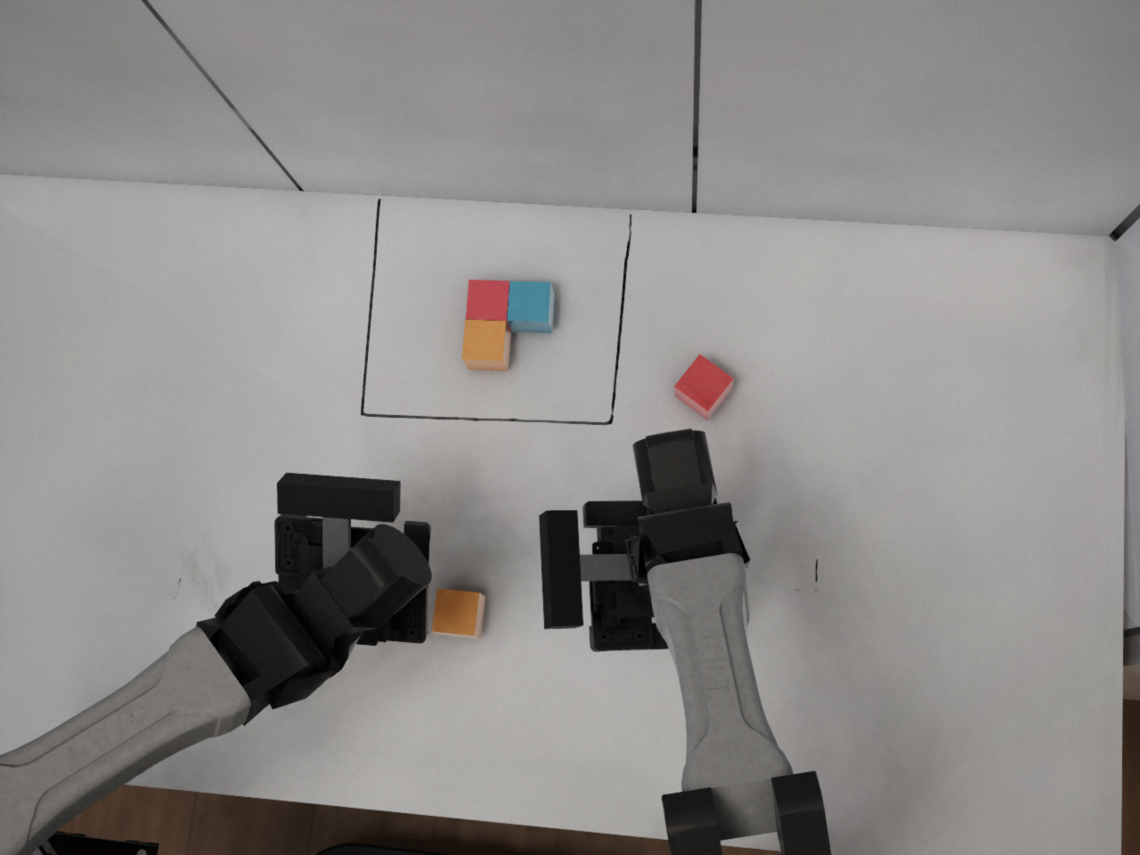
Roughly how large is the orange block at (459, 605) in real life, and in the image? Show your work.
Actual size ≈ 4.2 cm
Opposite edges: (456, 635), (461, 590)
Size in the image = sqrt((461 - 456)^2 + (635 - 590)^2) = 45 px
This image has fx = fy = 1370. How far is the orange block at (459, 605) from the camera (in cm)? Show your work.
Distance = focal length * actual size / size in the image = 1370 * 4.2 / 45 = 127.9 cm
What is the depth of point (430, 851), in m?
1.801
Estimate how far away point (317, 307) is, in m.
1.377
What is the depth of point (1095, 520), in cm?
126.8
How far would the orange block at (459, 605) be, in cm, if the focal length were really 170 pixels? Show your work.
Distance = focal length * actual size / size in the image = 170 * 4.2 / 45 = 15.9 cm
